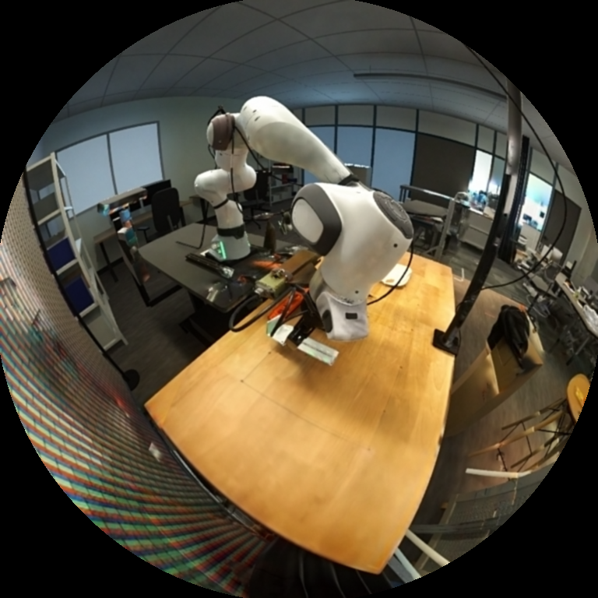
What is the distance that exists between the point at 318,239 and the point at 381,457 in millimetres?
398

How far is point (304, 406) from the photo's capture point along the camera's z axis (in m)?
0.393

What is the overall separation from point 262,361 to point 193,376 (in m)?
0.176

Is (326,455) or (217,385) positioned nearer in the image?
(326,455)

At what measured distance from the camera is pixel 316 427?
355 mm

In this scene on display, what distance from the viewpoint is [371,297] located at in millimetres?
678

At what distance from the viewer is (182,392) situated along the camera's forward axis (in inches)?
15.64

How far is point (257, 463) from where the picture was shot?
0.961 feet

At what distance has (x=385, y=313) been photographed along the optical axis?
0.616 meters

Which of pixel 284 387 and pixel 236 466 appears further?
pixel 284 387

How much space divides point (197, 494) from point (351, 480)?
79.6cm

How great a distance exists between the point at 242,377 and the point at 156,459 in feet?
2.321

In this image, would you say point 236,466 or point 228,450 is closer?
point 236,466

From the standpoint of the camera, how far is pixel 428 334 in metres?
0.539

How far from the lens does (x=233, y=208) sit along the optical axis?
0.754 m

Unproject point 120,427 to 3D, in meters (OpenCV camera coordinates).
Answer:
(-0.712, 0.510, 0.503)

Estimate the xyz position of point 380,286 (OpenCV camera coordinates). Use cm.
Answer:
(29.9, -4.4, 73.0)
